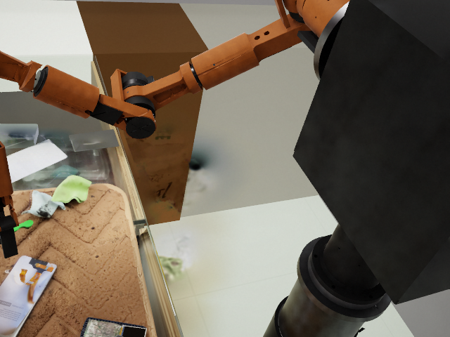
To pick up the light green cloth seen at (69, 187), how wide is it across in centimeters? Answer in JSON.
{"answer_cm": 6.9}
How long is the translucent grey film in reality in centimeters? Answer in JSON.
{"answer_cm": 11.8}
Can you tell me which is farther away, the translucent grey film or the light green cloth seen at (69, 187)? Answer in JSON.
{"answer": "translucent grey film"}
